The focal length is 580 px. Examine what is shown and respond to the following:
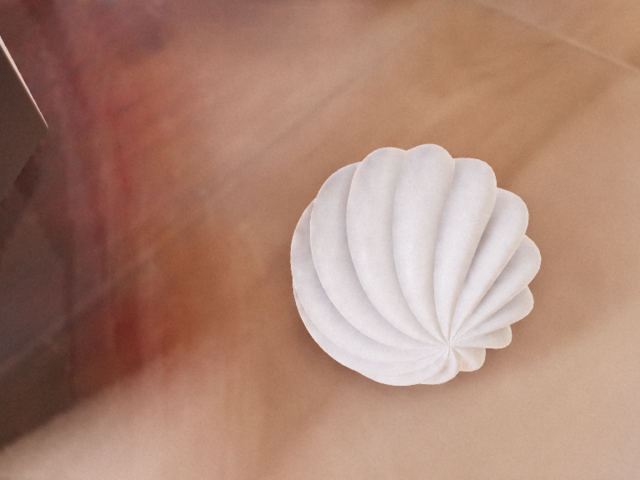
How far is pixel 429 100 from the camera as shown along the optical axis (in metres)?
0.228

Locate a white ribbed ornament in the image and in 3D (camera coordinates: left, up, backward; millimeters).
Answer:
[409,253], at (-19, -3, -120)

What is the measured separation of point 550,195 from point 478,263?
0.305 ft

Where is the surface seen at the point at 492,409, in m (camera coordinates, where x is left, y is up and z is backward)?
(-0.048, -0.047, -0.160)

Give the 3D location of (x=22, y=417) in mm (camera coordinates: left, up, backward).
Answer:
(84, -50, -162)

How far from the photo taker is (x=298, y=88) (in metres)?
0.234

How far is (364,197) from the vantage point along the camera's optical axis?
0.414ft

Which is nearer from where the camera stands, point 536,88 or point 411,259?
point 411,259

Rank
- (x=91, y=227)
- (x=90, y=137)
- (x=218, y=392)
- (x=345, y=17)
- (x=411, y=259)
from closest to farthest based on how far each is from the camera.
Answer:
(x=411, y=259) < (x=218, y=392) < (x=91, y=227) < (x=90, y=137) < (x=345, y=17)

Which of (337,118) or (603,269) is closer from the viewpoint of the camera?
(603,269)

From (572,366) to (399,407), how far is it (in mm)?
52

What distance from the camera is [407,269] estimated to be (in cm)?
12.0

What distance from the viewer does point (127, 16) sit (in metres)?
0.263

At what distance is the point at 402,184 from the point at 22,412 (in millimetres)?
124

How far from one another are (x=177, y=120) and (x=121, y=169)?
3.0 cm

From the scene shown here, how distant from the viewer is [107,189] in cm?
20.7

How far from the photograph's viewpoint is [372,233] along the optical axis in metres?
0.123

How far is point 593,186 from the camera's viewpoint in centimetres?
20.3
